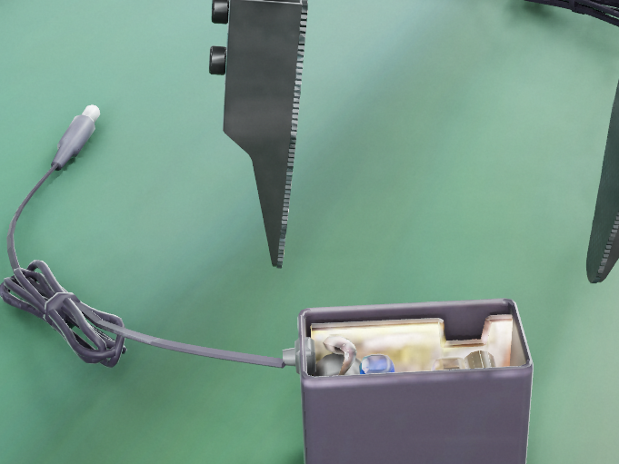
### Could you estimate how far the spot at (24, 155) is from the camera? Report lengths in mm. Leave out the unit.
444

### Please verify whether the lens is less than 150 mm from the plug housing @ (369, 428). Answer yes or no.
No

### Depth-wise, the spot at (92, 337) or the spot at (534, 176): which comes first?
spot at (92, 337)

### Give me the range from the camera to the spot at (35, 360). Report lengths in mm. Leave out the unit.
350

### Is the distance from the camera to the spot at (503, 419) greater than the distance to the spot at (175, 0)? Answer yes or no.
No

